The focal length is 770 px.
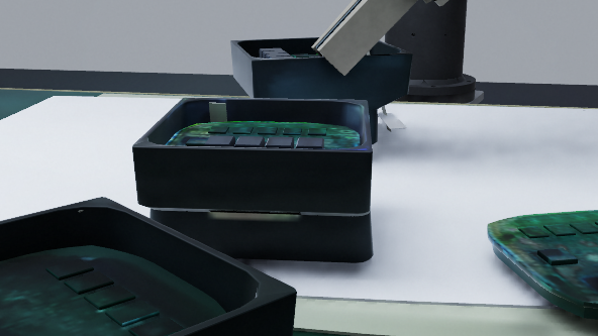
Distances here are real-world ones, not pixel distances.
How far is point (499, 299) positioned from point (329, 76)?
185 millimetres

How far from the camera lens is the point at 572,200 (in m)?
0.383

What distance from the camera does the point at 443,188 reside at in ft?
1.314

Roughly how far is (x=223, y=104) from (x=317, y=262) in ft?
0.311

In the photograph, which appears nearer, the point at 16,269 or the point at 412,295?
the point at 16,269

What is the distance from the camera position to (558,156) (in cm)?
45.8

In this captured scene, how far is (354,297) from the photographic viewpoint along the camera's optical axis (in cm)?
27.9

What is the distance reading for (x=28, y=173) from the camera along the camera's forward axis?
422 millimetres

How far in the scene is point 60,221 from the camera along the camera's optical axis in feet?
0.727

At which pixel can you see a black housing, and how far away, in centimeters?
[327,220], 30.1 centimeters

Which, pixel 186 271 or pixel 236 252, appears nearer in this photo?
pixel 186 271

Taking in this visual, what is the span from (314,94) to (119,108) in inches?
8.40

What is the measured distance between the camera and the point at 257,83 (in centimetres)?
41.9

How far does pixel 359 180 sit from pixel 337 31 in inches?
6.10

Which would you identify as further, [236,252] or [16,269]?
[236,252]

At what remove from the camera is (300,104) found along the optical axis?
0.361 meters

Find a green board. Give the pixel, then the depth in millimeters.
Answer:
(557,251), 284 millimeters

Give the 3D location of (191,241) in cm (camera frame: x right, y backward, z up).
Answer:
(-2.8, -19.8, -1.9)

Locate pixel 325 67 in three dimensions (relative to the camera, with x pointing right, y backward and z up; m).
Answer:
(0.015, -0.424, 0.055)
